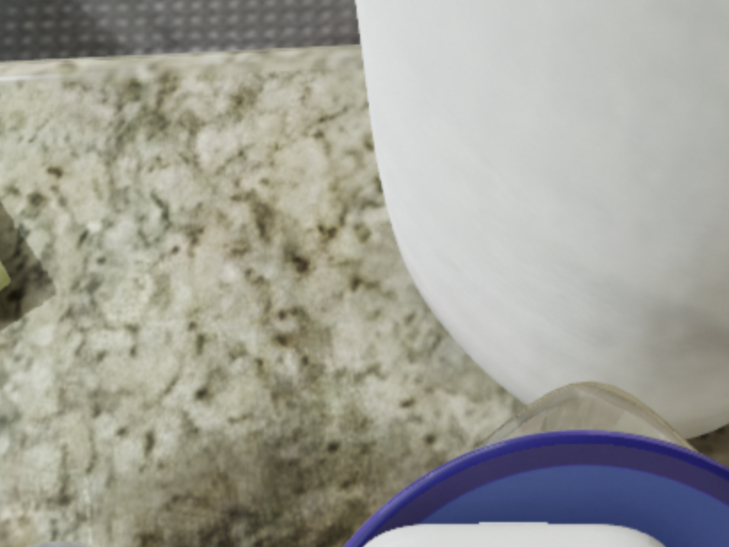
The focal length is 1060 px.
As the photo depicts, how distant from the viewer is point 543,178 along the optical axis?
0.184 metres

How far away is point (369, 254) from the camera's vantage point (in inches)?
15.61

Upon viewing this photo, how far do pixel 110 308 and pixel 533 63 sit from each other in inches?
10.99

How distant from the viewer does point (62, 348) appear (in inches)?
15.66

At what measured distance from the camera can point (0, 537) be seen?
379mm

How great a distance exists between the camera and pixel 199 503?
37.5cm

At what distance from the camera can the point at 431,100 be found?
0.202 m

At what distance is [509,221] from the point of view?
0.217 metres

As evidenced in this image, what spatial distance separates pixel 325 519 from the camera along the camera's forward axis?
1.209 feet

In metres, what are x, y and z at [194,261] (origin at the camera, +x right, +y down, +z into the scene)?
(-0.062, -0.005, 0.403)

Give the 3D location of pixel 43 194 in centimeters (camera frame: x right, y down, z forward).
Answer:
(-12.1, -3.1, 41.8)

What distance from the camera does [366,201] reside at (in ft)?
1.323

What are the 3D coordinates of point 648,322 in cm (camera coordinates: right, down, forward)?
(6.0, 1.0, 22.0)
